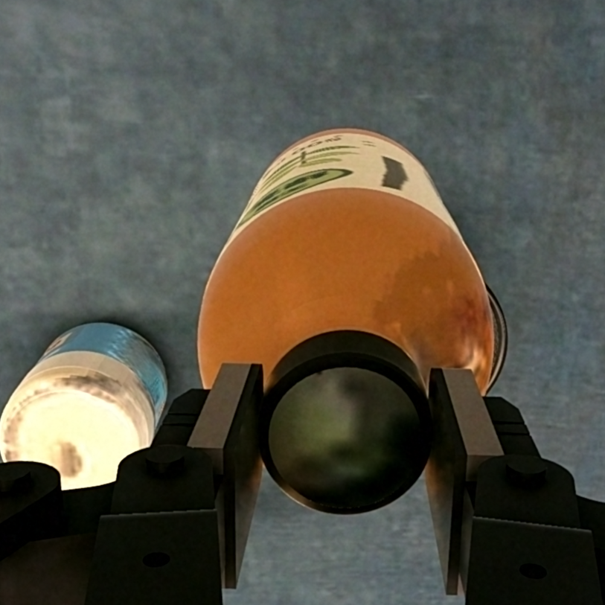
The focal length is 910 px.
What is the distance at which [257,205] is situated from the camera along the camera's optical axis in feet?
0.713

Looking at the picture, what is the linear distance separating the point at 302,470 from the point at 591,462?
0.444 metres

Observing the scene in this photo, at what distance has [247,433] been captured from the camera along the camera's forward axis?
138 millimetres

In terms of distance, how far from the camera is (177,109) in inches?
19.53

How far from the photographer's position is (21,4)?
481mm

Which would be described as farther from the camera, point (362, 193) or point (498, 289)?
point (498, 289)

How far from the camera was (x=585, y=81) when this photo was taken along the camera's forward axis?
1.606ft

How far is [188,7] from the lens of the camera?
0.481 m

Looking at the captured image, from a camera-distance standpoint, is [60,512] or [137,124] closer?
[60,512]

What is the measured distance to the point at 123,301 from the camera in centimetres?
52.8

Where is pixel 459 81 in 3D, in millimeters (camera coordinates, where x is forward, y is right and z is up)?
(490, 85, 119)

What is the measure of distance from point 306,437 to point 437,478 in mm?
23

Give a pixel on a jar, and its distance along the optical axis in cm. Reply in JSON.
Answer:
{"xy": [143, 365], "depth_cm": 50.5}

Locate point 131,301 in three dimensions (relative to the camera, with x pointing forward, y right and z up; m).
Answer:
(0.528, -0.099, 0.000)

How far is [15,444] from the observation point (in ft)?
1.527

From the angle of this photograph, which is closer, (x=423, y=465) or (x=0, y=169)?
(x=423, y=465)

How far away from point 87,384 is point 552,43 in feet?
0.988

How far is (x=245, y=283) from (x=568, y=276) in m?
0.381
